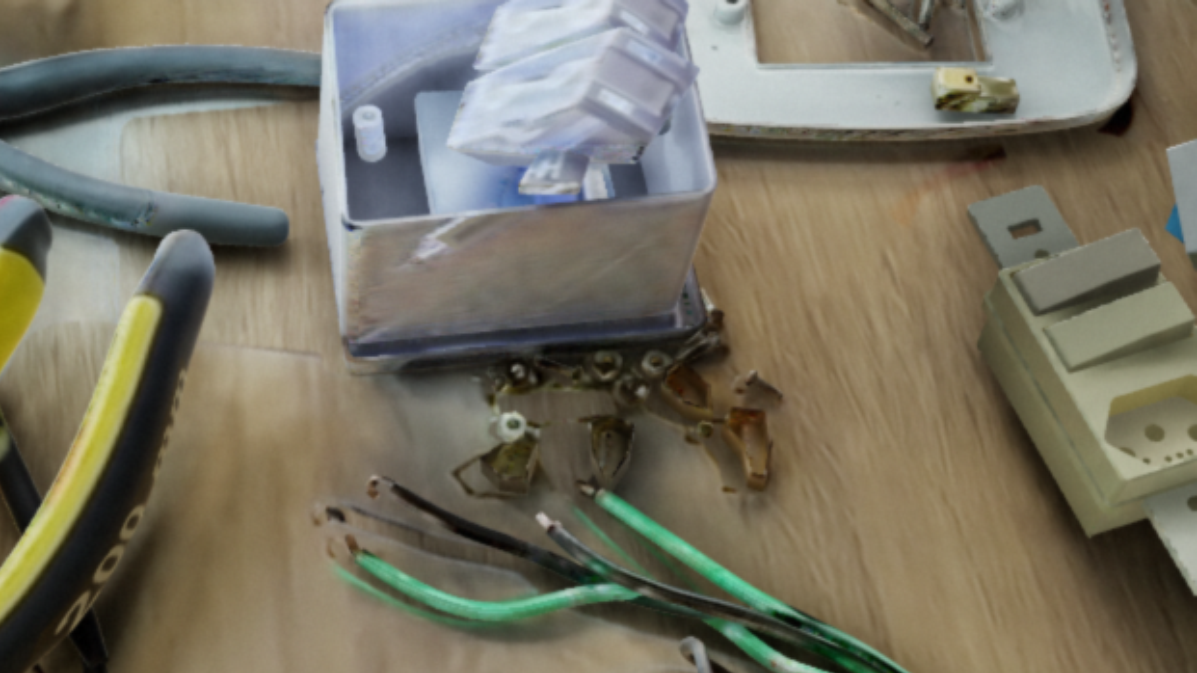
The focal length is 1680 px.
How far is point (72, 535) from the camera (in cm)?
34.0
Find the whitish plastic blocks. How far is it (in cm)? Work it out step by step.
Position in the image: (610, 93)
Edges: (463, 97), (682, 97)
Size in the image = 682 - 463 = 219 px
Actual size: about 4.7 cm
Depth = focal length * actual size / size in the image = 1680 * 4.7 / 219 = 36.1 cm
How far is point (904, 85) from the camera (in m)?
0.43
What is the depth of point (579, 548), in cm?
36.0
